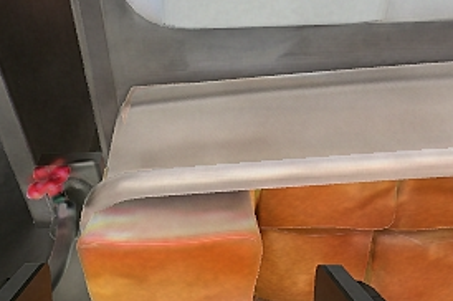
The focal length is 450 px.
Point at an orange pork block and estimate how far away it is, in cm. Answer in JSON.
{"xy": [212, 235], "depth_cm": 19.3}
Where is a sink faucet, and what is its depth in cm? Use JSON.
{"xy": [71, 205], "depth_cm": 47.1}
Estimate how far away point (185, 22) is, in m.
0.218
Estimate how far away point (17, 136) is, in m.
0.470
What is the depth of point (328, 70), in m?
0.261
